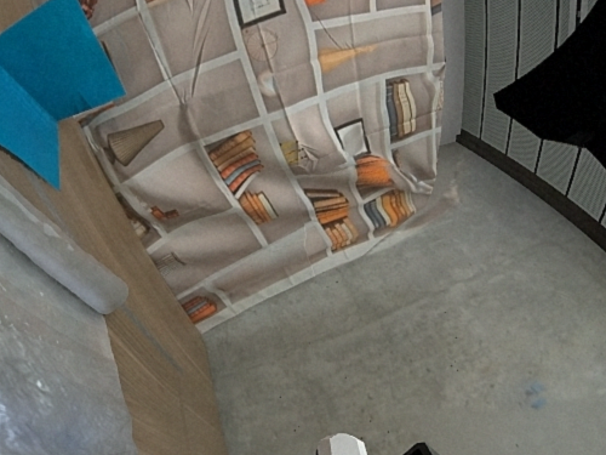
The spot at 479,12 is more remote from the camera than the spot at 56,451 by 41.9 inches.
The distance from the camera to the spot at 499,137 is 59.0 inches.
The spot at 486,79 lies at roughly 56.3 inches from the camera.
